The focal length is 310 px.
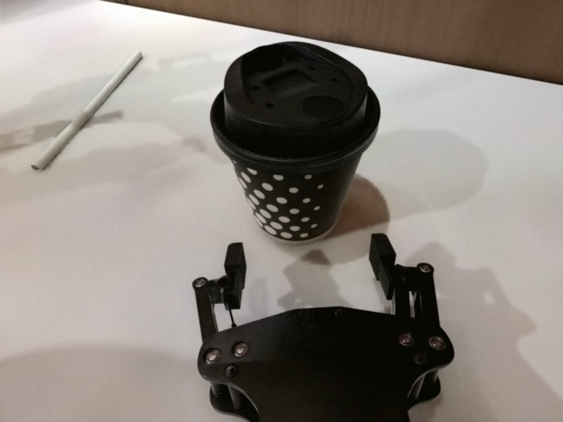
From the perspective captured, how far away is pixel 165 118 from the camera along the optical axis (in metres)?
0.318

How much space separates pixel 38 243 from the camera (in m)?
0.228

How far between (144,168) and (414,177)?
229 millimetres

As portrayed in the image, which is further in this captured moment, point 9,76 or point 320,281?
point 9,76

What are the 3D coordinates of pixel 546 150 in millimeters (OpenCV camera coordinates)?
(225, -51, 262)

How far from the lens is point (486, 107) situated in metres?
0.304

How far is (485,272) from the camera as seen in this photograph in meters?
0.197

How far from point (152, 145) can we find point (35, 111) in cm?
16.1

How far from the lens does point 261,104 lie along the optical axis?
146 mm

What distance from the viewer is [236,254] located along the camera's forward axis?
6.41 inches

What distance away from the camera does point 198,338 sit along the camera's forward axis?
180 mm

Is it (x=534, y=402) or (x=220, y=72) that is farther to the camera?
(x=220, y=72)

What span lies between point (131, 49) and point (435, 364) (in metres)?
0.493

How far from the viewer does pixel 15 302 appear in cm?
20.0

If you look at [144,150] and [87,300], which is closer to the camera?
[87,300]

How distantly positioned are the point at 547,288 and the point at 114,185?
31.9 cm

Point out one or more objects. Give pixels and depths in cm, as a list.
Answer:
- white straw (126,67): 37.6 cm
- black cup lid (305,70): 16.4 cm

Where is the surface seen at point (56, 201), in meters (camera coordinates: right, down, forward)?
(-0.184, -0.008, 0.254)
